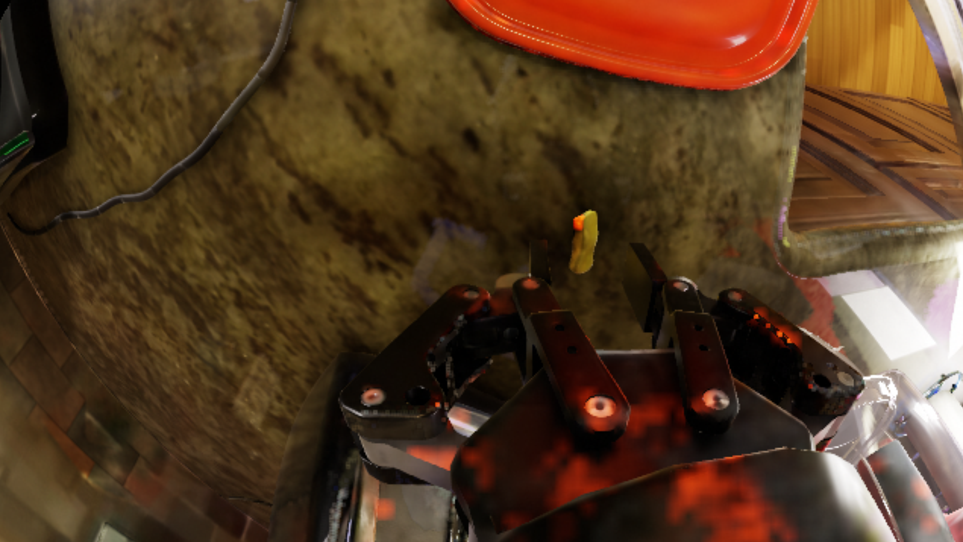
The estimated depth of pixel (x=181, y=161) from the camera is 147 mm.
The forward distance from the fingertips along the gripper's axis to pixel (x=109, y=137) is 6 mm.
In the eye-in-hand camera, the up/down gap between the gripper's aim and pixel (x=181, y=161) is 58 mm up.
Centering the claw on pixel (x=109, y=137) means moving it 265 mm left and 84 mm up.
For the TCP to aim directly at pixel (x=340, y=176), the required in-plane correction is 108 mm left and 37 mm up.
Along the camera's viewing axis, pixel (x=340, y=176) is 163 mm out.
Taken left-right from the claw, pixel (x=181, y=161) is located 201 mm left.
